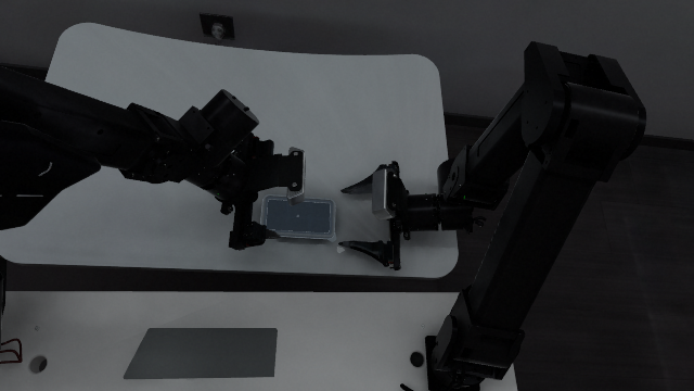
Judging by eye, pixel <517, 217> is 0.441 meters from the camera.
Judging by eye, pixel <466, 261> is 1.454 meters from the camera.
Judging by eye, pixel <332, 0> is 1.164 meters from the camera.
Judging by eye, pixel <451, 205> is 0.685 meters from the camera.
